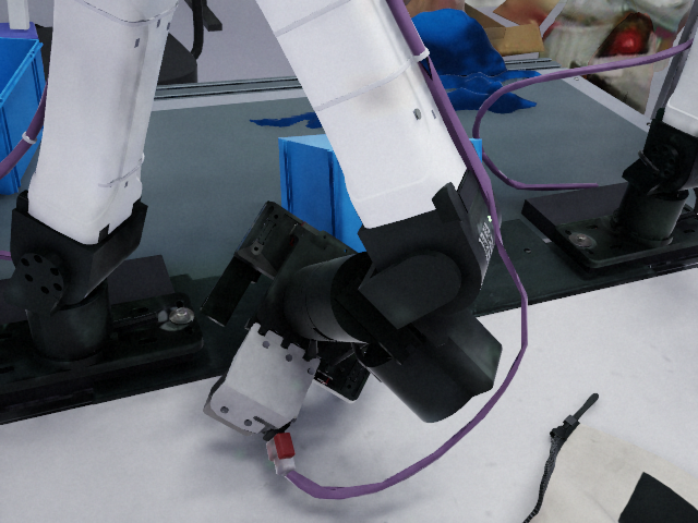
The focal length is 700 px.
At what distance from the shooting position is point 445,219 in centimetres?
36.1

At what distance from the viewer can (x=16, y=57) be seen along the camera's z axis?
883 millimetres

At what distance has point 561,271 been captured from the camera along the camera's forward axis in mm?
766

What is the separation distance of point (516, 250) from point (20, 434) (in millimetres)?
528

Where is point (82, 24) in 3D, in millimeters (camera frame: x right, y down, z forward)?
(-144, -128, 379)

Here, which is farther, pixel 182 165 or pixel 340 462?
pixel 182 165

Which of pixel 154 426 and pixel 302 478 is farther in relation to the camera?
pixel 154 426

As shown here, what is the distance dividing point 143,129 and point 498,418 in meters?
0.37

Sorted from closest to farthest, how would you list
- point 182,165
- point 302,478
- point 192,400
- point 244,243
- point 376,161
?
point 376,161
point 302,478
point 244,243
point 192,400
point 182,165

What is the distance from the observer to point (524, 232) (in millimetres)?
822

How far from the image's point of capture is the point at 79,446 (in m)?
0.53

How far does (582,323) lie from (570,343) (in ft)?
0.12

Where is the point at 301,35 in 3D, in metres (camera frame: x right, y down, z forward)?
(-0.023, -0.109, 0.340)

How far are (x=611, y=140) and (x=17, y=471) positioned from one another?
90.0 centimetres

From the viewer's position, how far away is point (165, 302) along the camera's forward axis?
62.5 cm

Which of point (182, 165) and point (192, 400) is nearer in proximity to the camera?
point (192, 400)

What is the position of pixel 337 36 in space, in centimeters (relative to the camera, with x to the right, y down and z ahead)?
(-0.5, -10.7, 33.5)

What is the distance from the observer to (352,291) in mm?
423

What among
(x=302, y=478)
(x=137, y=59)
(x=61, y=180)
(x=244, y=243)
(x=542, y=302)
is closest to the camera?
(x=137, y=59)

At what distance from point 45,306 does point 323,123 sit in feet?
0.87

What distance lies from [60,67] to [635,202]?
0.60m

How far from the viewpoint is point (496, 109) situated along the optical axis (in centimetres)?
109.8

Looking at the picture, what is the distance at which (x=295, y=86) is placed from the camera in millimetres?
1117
